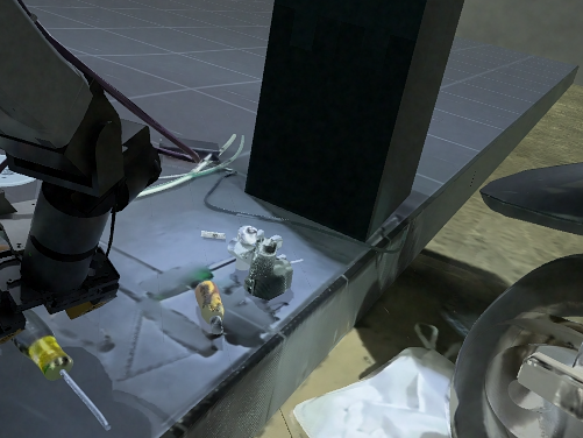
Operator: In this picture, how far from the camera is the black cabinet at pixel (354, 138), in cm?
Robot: From the look of it, the black cabinet at pixel (354, 138) is 92.4 cm from the camera.
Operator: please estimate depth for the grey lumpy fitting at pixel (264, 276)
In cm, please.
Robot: From where the picture was taken, the grey lumpy fitting at pixel (264, 276) is about 76.3 cm away.
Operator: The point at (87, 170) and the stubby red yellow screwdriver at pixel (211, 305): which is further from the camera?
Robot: Comparing how far the point at (87, 170) and the stubby red yellow screwdriver at pixel (211, 305) are from the camera, the farther is the stubby red yellow screwdriver at pixel (211, 305).
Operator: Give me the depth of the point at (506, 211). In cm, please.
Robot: The point at (506, 211) appears at a camera distance of 75.7 cm.
